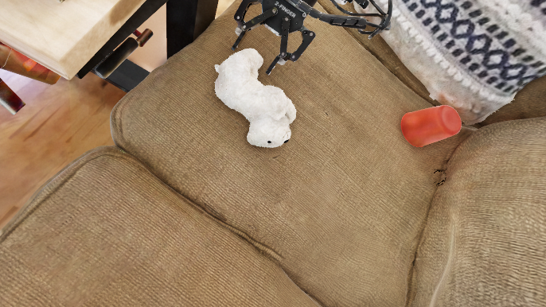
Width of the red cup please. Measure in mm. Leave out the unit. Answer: 68
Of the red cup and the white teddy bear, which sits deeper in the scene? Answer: red cup
